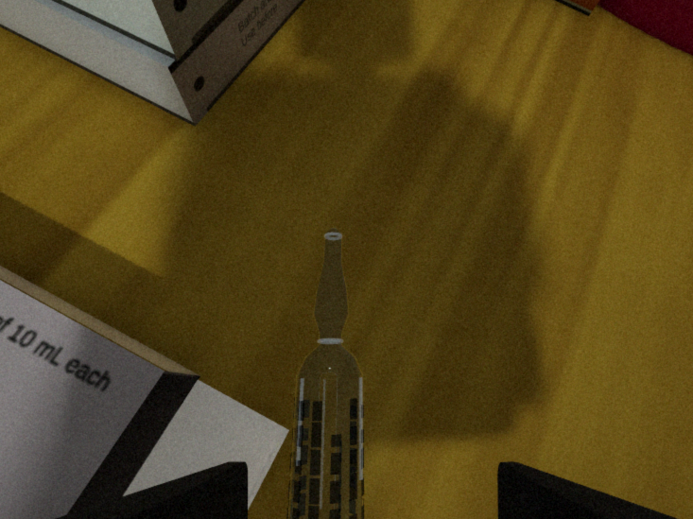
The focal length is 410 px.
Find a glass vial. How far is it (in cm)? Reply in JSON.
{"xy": [331, 410], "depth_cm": 9.2}
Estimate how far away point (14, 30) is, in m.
0.135
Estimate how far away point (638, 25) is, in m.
0.182
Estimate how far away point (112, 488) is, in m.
0.092
